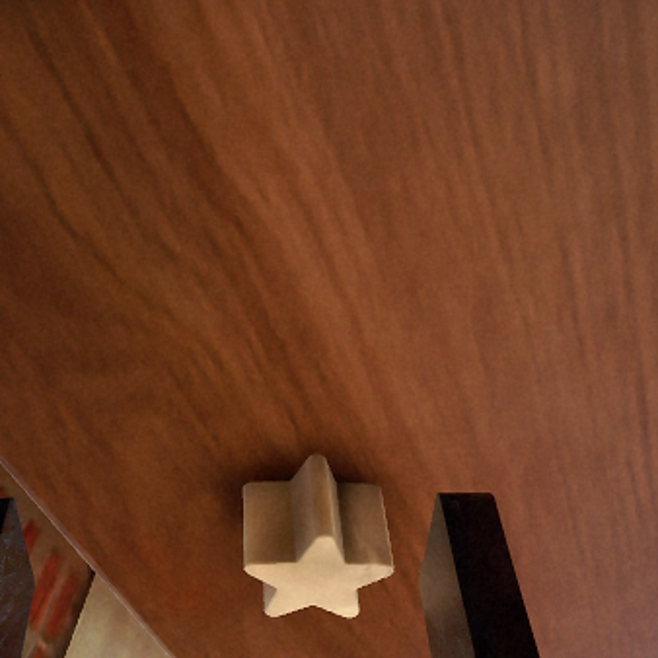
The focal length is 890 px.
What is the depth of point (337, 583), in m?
0.210
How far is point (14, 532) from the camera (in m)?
0.120
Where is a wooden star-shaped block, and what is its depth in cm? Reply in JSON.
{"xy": [326, 557], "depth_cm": 20.3}
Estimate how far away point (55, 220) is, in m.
0.171
